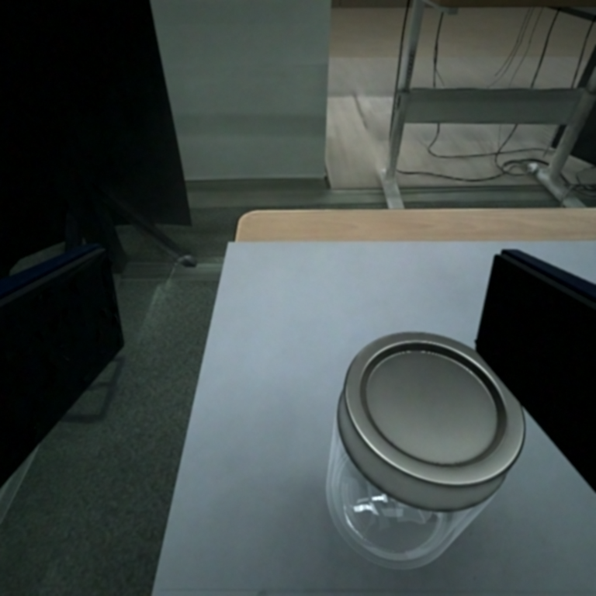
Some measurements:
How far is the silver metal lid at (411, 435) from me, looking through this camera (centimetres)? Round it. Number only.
15
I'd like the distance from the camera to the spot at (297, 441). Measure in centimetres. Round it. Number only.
25
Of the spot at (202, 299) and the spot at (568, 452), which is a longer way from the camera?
spot at (202, 299)
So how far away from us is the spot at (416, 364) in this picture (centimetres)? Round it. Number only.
17
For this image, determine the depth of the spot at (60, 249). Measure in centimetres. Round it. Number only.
141
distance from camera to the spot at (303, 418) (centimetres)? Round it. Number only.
27
